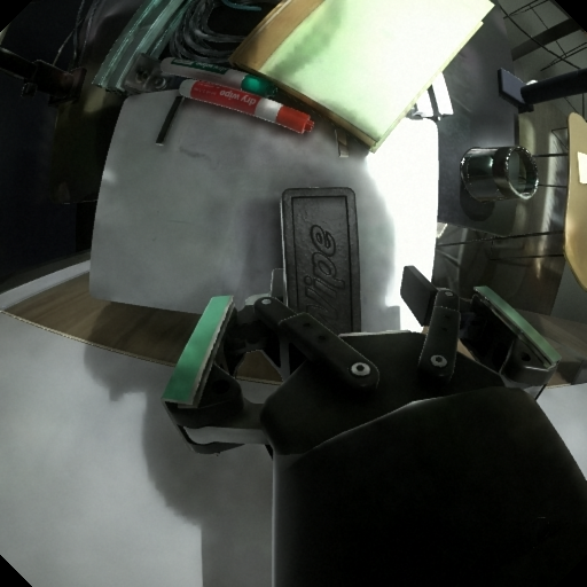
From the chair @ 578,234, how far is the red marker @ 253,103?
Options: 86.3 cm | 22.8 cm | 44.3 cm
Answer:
86.3 cm
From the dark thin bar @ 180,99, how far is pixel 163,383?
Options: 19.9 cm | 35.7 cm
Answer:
35.7 cm
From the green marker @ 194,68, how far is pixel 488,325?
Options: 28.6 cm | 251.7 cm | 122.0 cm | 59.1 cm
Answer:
28.6 cm
